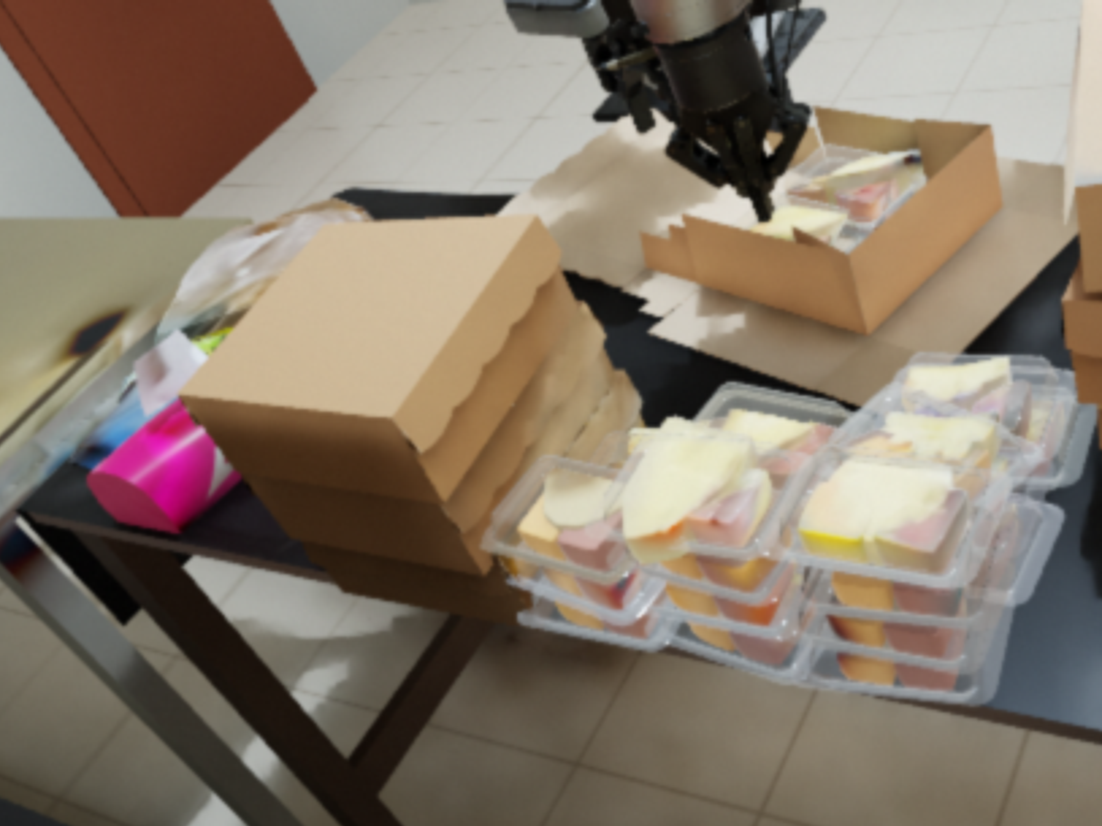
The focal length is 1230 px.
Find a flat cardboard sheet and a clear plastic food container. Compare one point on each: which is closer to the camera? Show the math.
Flat cardboard sheet: pixel (773, 334), depth ≈ 113.3 cm
Clear plastic food container: pixel (911, 534), depth ≈ 68.8 cm
Compare the depths: 68.8 < 113.3
Closer to the camera: clear plastic food container
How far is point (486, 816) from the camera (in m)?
1.93
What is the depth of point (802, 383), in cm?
106.7
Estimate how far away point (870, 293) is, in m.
1.07
